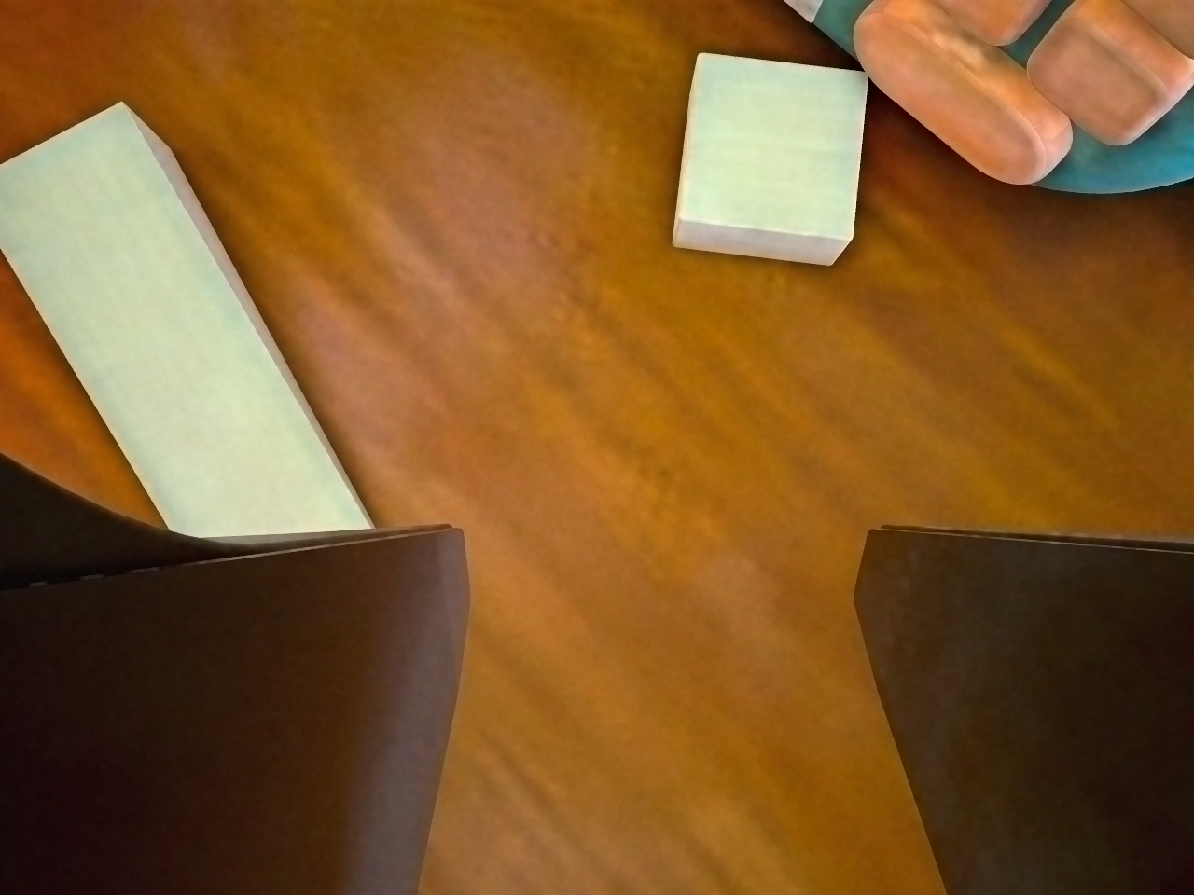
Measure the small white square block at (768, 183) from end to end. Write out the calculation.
Real size ≈ 3.2 cm
Opposite edges: (760, 257), (783, 62)
Size in the image = √((783 - 760)² + (257 - 62)²) = 196 px
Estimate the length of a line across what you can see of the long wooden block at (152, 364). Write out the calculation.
Real size ≈ 3.0 cm
Opposite edges: (90, 398), (257, 308)
Size in the image = √((257 - 90)² + (398 - 308)²) = 190 px
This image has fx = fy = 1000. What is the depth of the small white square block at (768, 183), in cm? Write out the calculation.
Distance = focal length × real size / size in the image = 1000 × 3.2 / 196 = 16.3 cm
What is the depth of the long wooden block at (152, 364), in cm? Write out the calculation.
Distance = focal length × real size / size in the image = 1000 × 3.0 / 190 = 15.8 cm
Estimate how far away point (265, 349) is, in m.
0.166
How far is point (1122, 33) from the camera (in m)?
0.122
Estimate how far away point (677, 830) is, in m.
0.167
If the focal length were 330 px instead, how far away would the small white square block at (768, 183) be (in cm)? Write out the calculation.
Distance = focal length × real size / size in the image = 330 × 3.2 / 196 = 5.4 cm
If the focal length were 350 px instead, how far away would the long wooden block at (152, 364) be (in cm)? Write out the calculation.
Distance = focal length × real size / size in the image = 350 × 3.0 / 190 = 5.5 cm
